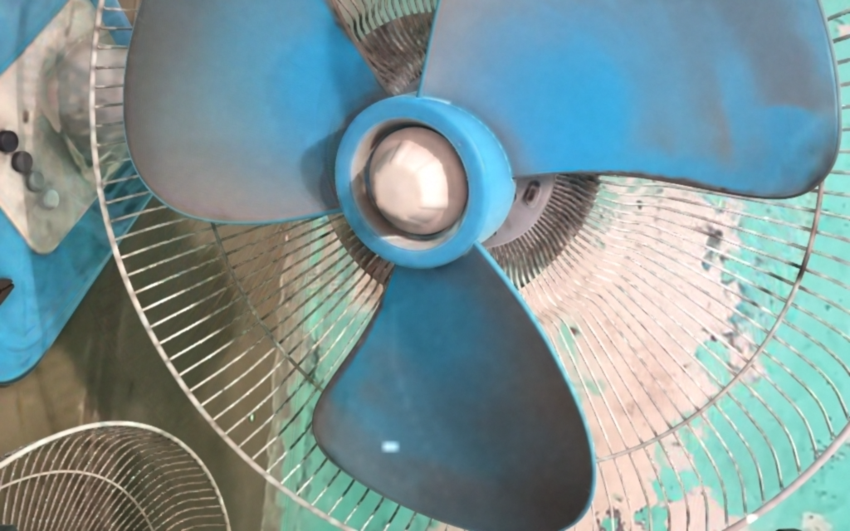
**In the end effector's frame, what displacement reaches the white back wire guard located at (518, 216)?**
Go 6 cm to the right, 10 cm down and 34 cm forward.

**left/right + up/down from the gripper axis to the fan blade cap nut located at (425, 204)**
To center the fan blade cap nut located at (425, 204) on the tool axis, the gripper moves 1 cm to the right and 7 cm down.

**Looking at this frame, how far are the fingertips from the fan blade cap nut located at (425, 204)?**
approx 30 cm

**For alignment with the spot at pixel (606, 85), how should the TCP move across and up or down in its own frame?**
To center the spot at pixel (606, 85) on the tool axis, the gripper moves 9 cm to the right and 2 cm down.

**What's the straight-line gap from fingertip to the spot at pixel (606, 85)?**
About 31 cm.

